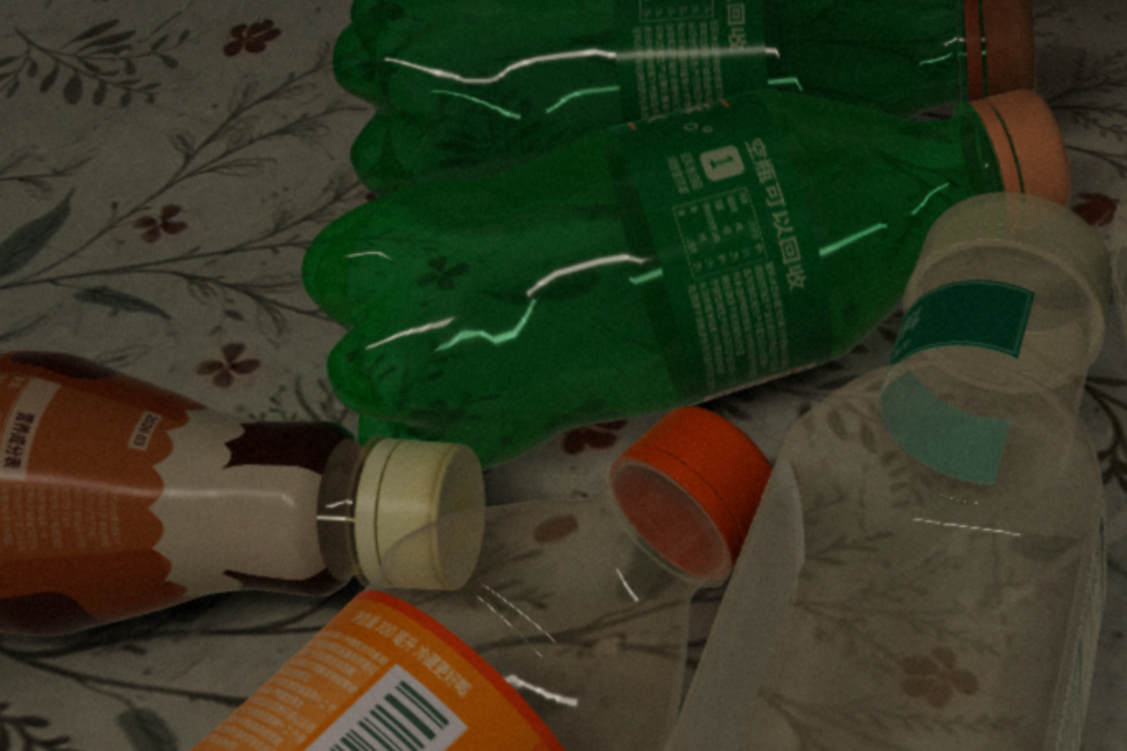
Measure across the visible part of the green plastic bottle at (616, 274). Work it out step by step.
Actual size ≈ 14.5 cm
Opposite edges: (326, 365), (996, 156)
Size in pixels = √((996 - 326)² + (365 - 156)²) = 702 px
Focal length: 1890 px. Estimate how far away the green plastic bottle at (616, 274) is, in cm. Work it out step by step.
Depth = focal length × actual size / size in pixels = 1890 × 14.5 / 702 = 39.0 cm
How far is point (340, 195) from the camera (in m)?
0.488
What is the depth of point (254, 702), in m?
0.308
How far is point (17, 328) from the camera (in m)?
0.469
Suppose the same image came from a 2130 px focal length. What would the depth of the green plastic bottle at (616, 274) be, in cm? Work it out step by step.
Depth = focal length × actual size / size in pixels = 2130 × 14.5 / 702 = 44.0 cm
